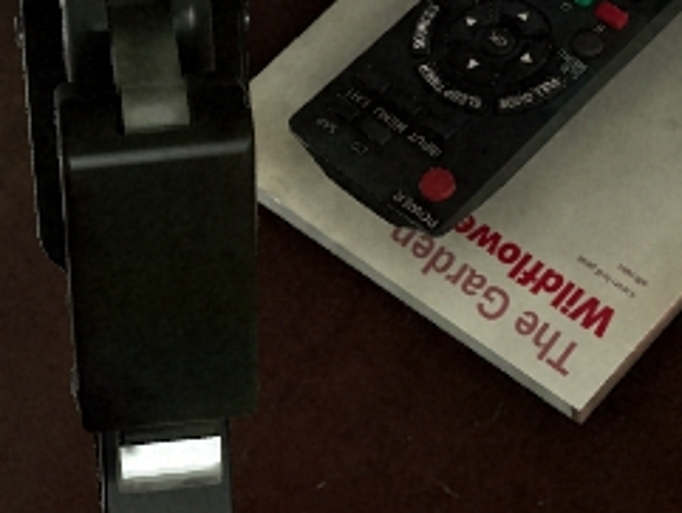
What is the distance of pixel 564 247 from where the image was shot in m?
0.51

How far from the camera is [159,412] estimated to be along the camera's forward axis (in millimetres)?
324

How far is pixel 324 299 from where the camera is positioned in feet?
1.69

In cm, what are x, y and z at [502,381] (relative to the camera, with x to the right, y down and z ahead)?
(3.8, 2.9, 49.7)

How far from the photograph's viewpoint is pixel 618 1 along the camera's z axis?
513 millimetres

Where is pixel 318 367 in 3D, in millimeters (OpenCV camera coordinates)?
(-5, 26, 506)

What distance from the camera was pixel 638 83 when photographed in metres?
0.53

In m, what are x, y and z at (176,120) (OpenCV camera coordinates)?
(-0.023, -0.019, 0.295)

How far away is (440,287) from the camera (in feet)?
1.65

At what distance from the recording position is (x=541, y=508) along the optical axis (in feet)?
1.57

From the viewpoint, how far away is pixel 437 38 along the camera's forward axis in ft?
1.69

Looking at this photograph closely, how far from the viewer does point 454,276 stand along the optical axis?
50.4cm
